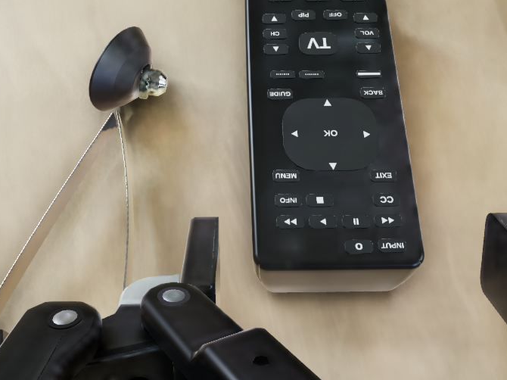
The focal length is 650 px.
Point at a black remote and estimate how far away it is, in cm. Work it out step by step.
Pixel: (310, 45)
Endpoints: (246, 99), (400, 93)
Apparent size = sqrt((400 - 246)^2 + (99 - 93)^2) = 154 px
Actual size: about 5.5 cm
Distance from the camera = focal length * actual size / apparent size = 650 * 5.5 / 154 = 23.2 cm
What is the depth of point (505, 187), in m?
0.25
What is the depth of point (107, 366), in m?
0.11
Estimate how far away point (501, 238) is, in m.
0.15
